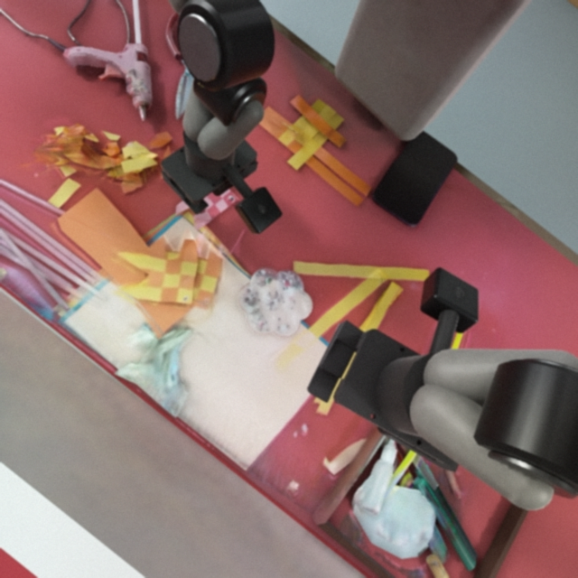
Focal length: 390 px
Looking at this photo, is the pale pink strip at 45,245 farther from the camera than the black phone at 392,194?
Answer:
No
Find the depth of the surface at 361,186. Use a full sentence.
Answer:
Seen from the camera, the surface at 361,186 lies at a depth of 24.2 inches.
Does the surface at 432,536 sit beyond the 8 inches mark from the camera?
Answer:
Yes
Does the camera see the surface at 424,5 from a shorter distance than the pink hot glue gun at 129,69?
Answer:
Yes
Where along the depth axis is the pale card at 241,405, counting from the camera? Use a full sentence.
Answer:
Looking through the camera, the pale card at 241,405 is about 19.9 inches away.
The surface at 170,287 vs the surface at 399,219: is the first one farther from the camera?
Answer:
No
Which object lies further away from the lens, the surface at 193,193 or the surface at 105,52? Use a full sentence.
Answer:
From the camera's viewpoint, the farther of the surface at 193,193 and the surface at 105,52 is the surface at 105,52.
